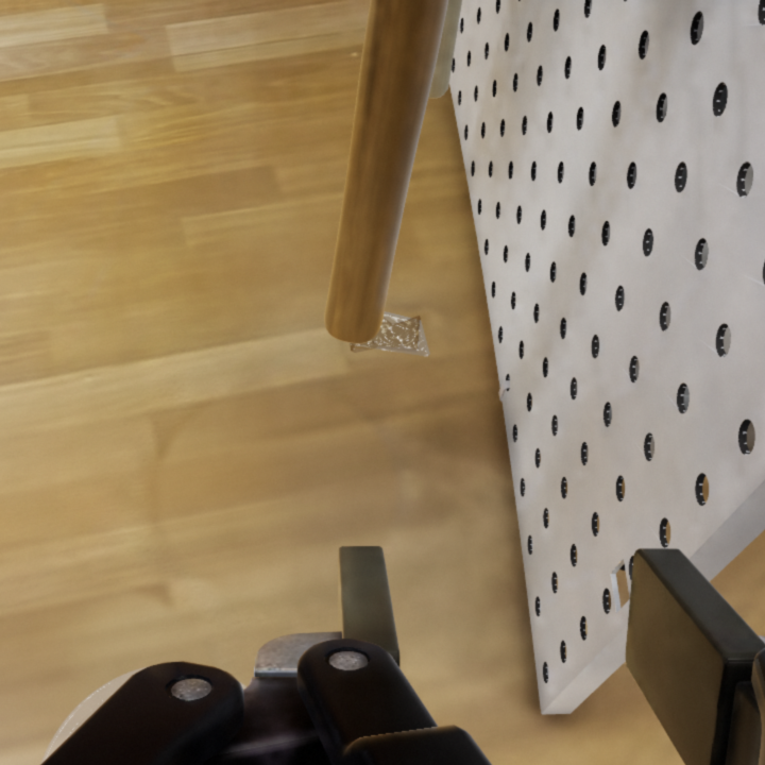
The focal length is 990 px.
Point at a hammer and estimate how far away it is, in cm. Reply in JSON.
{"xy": [412, 23], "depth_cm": 25.0}
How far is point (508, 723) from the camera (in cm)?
37.0
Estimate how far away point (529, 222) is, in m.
0.40
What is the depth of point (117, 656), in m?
0.38
